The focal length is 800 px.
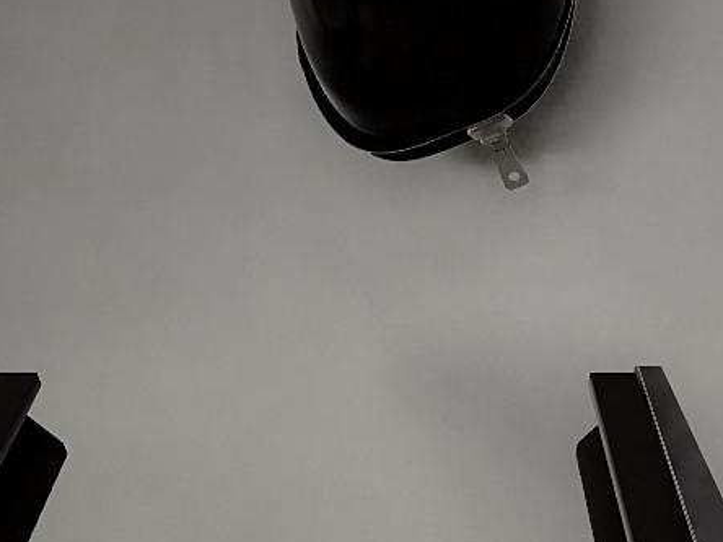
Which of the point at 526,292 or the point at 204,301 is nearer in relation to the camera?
the point at 526,292

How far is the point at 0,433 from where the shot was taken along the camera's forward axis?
0.12m

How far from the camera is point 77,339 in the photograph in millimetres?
264

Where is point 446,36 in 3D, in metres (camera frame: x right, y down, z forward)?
(0.017, -0.047, 0.161)

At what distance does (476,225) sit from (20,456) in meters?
0.12

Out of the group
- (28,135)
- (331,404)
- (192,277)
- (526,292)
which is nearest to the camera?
(526,292)

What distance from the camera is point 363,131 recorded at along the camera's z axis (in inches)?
7.28

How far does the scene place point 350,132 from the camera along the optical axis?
188 millimetres

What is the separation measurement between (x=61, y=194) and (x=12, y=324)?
0.05 meters

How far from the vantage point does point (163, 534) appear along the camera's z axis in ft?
0.81

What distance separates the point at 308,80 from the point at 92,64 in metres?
0.11

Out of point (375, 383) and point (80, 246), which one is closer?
point (375, 383)

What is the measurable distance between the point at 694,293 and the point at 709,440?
35 millimetres

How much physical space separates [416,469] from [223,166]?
0.347ft

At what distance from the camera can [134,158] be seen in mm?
258

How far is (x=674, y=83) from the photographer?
19.2 cm

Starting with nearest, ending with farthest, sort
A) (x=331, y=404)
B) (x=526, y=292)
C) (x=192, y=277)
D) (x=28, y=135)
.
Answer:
1. (x=526, y=292)
2. (x=331, y=404)
3. (x=192, y=277)
4. (x=28, y=135)

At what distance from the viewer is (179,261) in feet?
0.82

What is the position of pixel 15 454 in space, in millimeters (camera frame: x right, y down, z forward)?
(-57, 31, 136)

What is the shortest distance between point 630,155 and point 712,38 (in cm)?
3.3

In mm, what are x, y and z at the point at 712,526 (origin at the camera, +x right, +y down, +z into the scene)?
(47, 34, 104)

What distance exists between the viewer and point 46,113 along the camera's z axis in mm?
274
